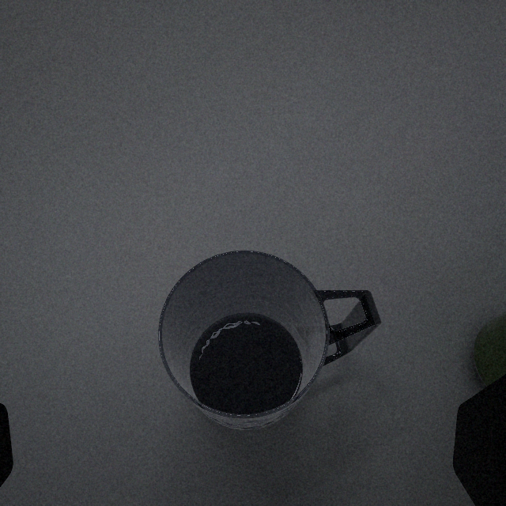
**teleop check: sideways distance from claw to the dark grey glass cup near column 229, row 340, in centimeters?**
left 1.1 cm

**Operator question: how far should I jog the arm left/right and up/down to center on the surface at column 191, row 7?
a. left 5.0 cm, down 16.3 cm
b. right 5.0 cm, down 16.3 cm
c. right 5.0 cm, up 16.3 cm
d. left 5.0 cm, up 16.3 cm**
d.

**Sideways distance, fingertips to the surface at column 356, row 76?
a. left 8.7 cm
b. right 8.7 cm**
b.

**With respect to the gripper, is the surface at column 160, row 307 located on the left or on the right?
a. left
b. right**
a.

**Along the gripper's forward direction, how far do the fingertips have left to the surface at column 160, row 307?
a. 24.3 cm
b. 14.3 cm**
a.

**How far is the dark grey glass cup near column 229, row 340 in front of your fingers, counting only the gripper's forward direction?
a. 22.6 cm
b. 44.6 cm**
a.

